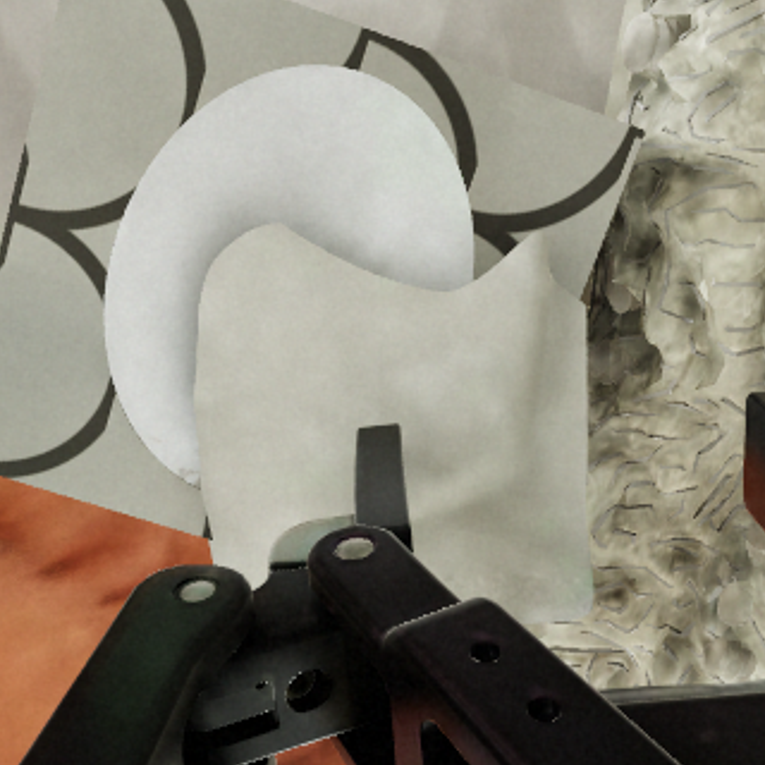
For a straight-on approach to the surface at (58, 555), what lateral and vertical repositioning does the gripper need first in inches?
Needs 5.3 in to the left and 4.0 in down to point at the surface at (58, 555).
Between the surface at (522, 560) and the surface at (29, 161), which lies closer to the gripper fingers?
Pretty sure it's the surface at (522, 560).
How far forward of the tool tip is the surface at (58, 555), along the tool axis in inches?
Estimated 5.5 in.
